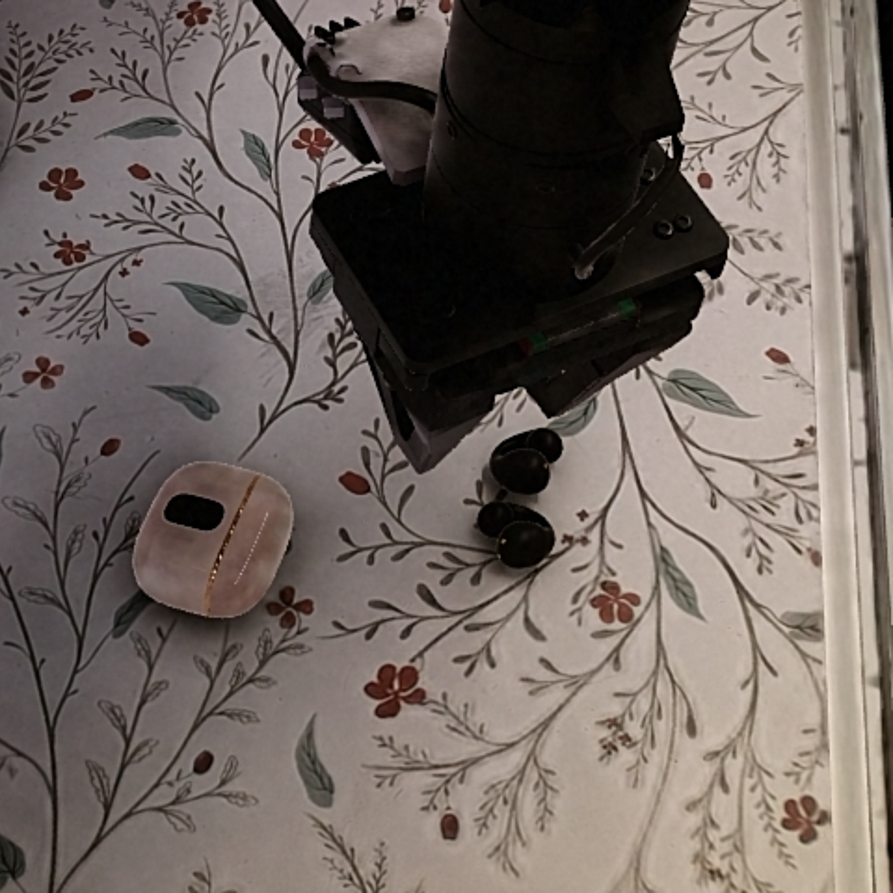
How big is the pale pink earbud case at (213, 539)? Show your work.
Real span ≈ 4.5 cm
Edges: (148, 513), (278, 565)
Span in pixels = √((278 − 148)² + (565 − 513)²) = 140 px
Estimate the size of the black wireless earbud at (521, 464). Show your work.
Real span ≈ 2.4 cm
Edges: (509, 492), (537, 428)
Span in pixels = √((537 − 509)² + (492 − 428)²) = 70 px
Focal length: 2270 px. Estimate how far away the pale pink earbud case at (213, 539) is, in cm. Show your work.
Depth = focal length × real span ÷ span in pixels = 2270 × 4.5 ÷ 140 = 73.0 cm
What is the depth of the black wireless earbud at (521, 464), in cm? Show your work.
Depth = focal length × real span ÷ span in pixels = 2270 × 2.4 ÷ 70 = 77.8 cm
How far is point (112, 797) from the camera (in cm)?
69.0
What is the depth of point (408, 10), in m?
0.684
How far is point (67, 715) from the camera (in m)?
0.709
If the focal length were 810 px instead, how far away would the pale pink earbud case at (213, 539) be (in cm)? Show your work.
Depth = focal length × real span ÷ span in pixels = 810 × 4.5 ÷ 140 = 26.0 cm
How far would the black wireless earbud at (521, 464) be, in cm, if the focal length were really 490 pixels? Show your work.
Depth = focal length × real span ÷ span in pixels = 490 × 2.4 ÷ 70 = 16.8 cm
